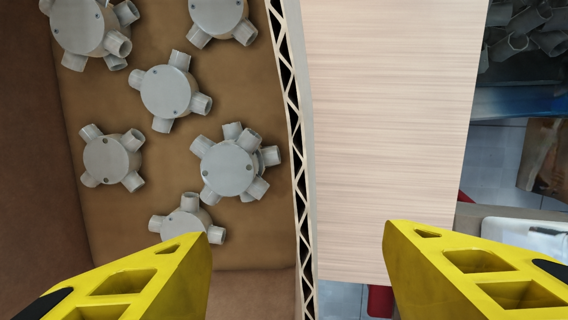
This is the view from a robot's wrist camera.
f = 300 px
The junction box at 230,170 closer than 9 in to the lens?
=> No.
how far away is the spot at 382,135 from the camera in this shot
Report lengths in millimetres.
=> The spot at 382,135 sits about 379 mm away.
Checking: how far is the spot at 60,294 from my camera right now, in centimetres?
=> Approximately 6.3 cm.
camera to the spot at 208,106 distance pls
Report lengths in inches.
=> The camera is 15.1 in from the spot at 208,106.
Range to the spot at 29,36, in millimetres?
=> Around 362 mm.
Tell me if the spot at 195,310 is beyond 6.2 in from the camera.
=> No.
